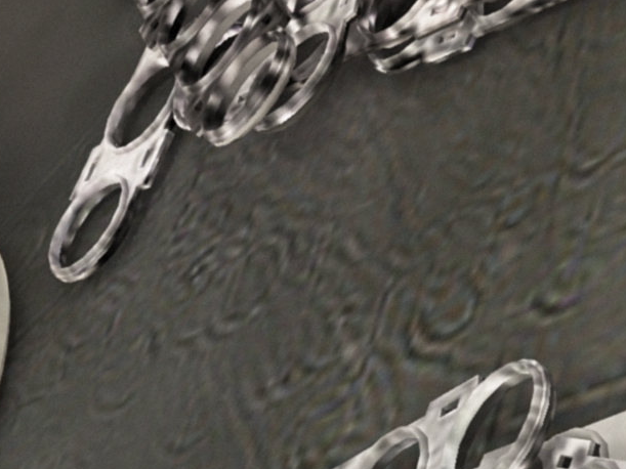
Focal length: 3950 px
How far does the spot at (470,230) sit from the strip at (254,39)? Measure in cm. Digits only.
5.6

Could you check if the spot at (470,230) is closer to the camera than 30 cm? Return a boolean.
false

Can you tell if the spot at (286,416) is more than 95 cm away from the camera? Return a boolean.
false

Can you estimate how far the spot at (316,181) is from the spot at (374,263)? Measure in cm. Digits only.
2.7

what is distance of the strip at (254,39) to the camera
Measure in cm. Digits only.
51.3

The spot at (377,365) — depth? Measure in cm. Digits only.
46.9

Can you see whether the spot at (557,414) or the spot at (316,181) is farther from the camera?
spot at (316,181)

